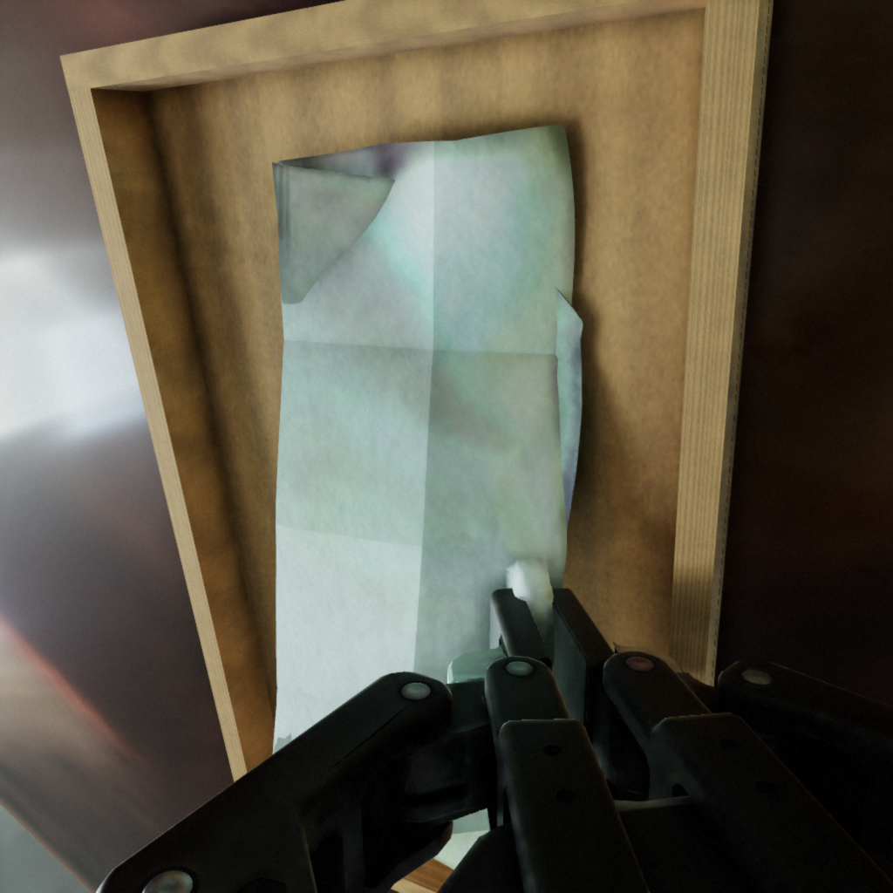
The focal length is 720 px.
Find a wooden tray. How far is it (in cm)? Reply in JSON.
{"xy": [124, 148], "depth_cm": 18.6}
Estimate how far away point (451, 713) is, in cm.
11.4
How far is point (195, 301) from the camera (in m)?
0.21
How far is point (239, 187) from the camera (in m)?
0.19
